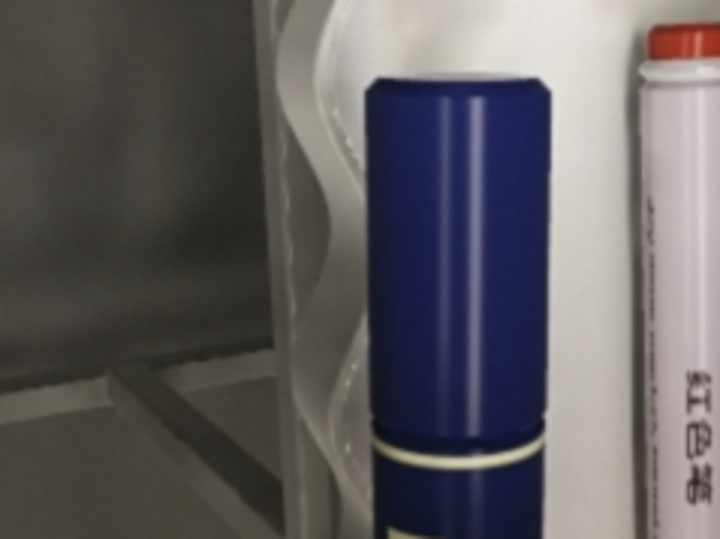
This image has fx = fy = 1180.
How far into the scene is the point at (x=465, y=106), counting from the camera (mm)?
93 millimetres
What is the depth value of the point at (x=546, y=158) (mm)?
99 millimetres
Report the depth value at the point at (x=552, y=368). (Unit: mm)
196 millimetres
Tell me how far into the scene the point at (x=474, y=468) sits, measured from the camera. (Unit: mm)
100 millimetres
How far apart are the point at (x=465, y=106) and the point at (x=552, y=368) in real space, point to point (mm)?
109 millimetres
Give me the depth of the point at (x=64, y=109). (Unit: mm)
737 millimetres
